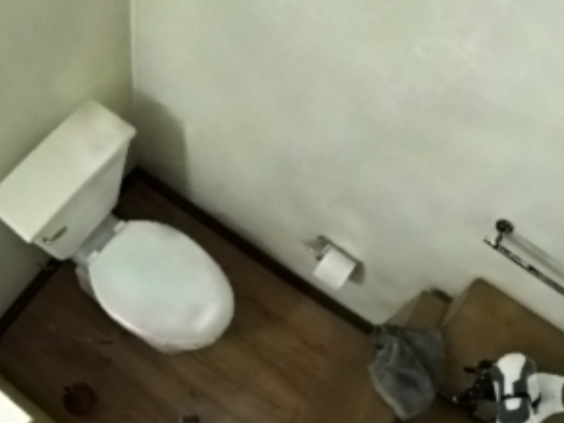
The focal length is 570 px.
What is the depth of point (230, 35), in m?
1.468
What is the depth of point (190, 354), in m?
2.169
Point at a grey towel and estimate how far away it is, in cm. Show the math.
Location: (393, 377)
Edges: (401, 419), (409, 328)
Apparent size = √((409 - 401)² + (419 - 328)²) = 91 px
True size ≈ 26.9 cm
Distance from the camera = focal length × true size / apparent size = 570 × 26.9 / 91 = 168.5 cm
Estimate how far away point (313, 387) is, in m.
2.235
